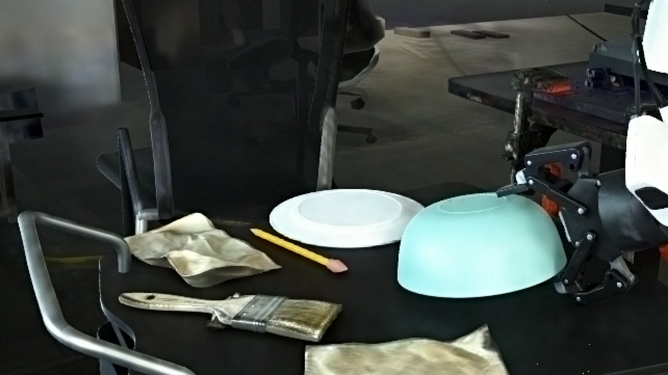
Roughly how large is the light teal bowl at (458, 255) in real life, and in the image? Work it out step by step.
Real span ≈ 15.9 cm
Edges: (398, 255), (558, 235)
Apparent span = √((558 − 398)² + (255 − 235)²) = 161 px
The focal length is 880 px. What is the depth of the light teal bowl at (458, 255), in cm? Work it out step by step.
Distance from the camera = focal length × real span ÷ apparent span = 880 × 15.9 ÷ 161 = 86.9 cm
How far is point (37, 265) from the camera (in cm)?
70.0
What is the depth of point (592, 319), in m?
0.834
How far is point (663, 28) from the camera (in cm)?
116.1
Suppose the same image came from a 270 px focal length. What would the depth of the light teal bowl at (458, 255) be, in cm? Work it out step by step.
Distance from the camera = focal length × real span ÷ apparent span = 270 × 15.9 ÷ 161 = 26.7 cm
